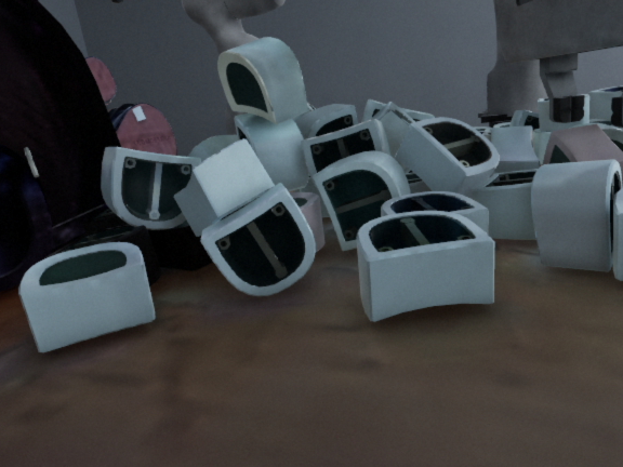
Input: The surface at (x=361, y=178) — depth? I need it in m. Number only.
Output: 0.252
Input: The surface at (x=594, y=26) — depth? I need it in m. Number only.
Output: 0.267
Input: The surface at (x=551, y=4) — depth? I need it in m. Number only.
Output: 0.306
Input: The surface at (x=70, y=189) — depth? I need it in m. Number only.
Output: 0.342
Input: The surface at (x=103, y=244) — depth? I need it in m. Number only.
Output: 0.224
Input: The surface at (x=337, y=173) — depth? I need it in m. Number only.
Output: 0.245
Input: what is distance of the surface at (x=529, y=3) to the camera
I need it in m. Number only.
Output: 0.331
